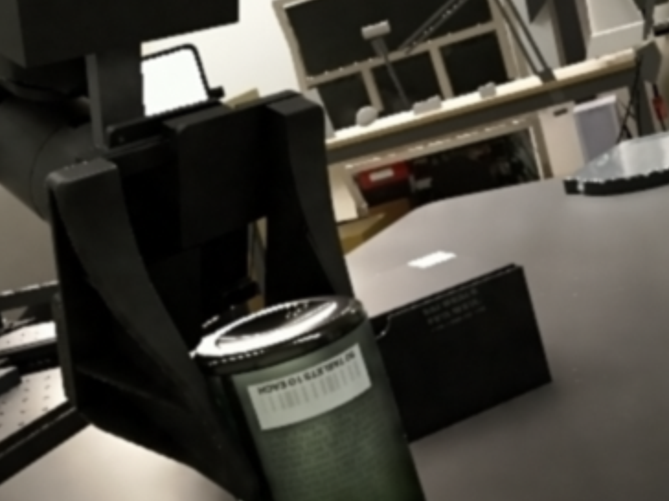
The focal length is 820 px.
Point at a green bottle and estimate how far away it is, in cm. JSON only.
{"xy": [368, 494], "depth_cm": 26.6}
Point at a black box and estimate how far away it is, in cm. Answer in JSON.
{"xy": [453, 355], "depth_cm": 47.2}
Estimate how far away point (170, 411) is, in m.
0.287
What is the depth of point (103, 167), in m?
0.261
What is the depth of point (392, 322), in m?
0.459
